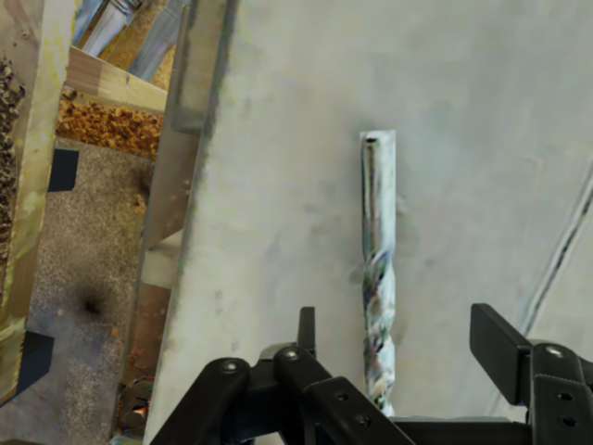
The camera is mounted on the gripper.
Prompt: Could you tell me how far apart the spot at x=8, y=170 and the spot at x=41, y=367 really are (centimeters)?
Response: About 107.0 cm

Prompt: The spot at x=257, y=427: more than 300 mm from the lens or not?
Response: Nope

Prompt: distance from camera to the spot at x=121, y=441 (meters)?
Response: About 0.340 m

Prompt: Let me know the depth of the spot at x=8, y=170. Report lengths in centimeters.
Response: About 32.7 cm

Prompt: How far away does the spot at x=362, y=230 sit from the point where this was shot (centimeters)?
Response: About 20.3 cm

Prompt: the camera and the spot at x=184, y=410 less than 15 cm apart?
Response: Yep

